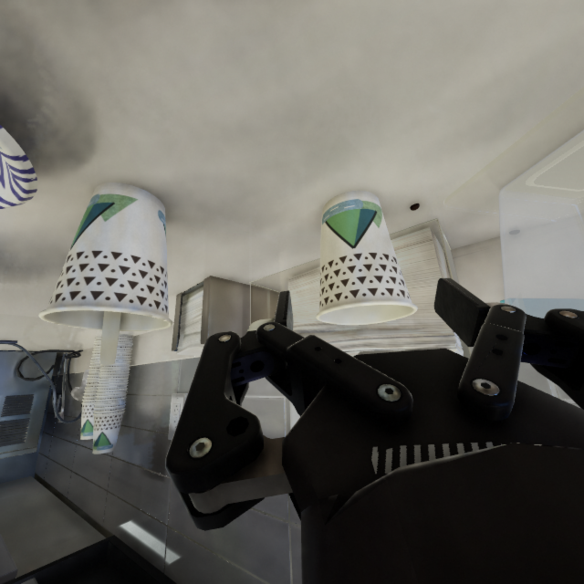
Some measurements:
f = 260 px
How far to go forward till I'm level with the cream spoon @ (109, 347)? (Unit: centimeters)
Approx. 3.9 cm.

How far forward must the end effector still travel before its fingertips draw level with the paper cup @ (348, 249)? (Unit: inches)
Approx. 2.5 in.

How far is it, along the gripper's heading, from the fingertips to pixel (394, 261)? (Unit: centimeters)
Approx. 6.3 cm.

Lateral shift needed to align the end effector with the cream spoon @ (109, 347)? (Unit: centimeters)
21.2 cm left.

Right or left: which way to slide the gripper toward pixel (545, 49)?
Right.

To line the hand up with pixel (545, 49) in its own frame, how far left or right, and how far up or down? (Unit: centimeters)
9.3 cm right, 12.9 cm up.

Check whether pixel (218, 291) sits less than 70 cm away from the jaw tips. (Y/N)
Y.

